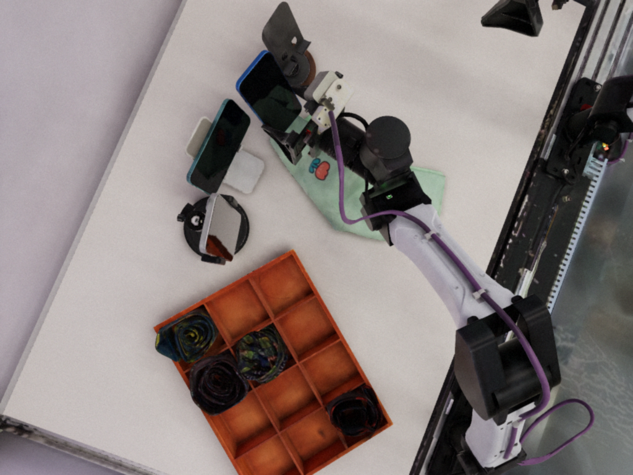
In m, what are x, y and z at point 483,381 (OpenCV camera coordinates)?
(0.169, 0.146, 0.417)

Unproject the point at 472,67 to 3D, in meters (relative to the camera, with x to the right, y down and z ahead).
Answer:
(0.298, -0.326, 0.787)

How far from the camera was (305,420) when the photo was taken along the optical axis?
0.73 m

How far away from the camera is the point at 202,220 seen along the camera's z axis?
540 millimetres

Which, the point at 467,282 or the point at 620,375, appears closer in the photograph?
the point at 467,282

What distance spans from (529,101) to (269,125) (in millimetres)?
513

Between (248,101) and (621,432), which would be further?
(621,432)

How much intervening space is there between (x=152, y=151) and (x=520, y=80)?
705mm

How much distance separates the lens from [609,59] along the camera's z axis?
0.81 m

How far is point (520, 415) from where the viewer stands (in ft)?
1.54

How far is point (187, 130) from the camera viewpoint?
735 mm

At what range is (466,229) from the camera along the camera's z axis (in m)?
0.78

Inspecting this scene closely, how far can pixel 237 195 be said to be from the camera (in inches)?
29.14

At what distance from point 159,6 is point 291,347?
2.097ft

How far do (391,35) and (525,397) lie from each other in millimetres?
650

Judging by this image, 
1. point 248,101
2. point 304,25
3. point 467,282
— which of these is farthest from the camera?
point 304,25

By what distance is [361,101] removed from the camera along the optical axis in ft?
2.51
